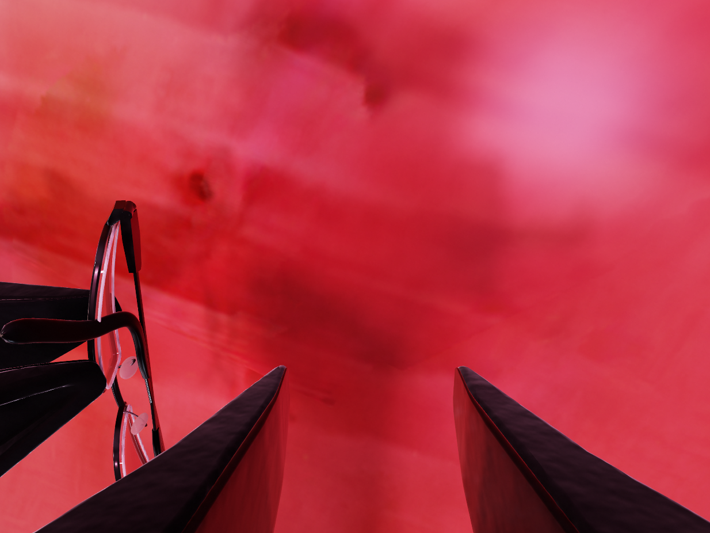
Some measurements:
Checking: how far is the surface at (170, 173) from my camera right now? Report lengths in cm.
About 31.5 cm.
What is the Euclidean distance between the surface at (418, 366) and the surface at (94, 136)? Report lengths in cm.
About 20.5 cm.
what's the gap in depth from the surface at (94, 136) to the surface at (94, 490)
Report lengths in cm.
About 6.6 cm.
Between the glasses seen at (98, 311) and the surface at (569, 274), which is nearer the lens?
The glasses seen at (98, 311).
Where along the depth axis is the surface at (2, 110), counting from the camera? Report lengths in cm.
About 32.4 cm.
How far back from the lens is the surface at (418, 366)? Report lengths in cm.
About 31.8 cm.
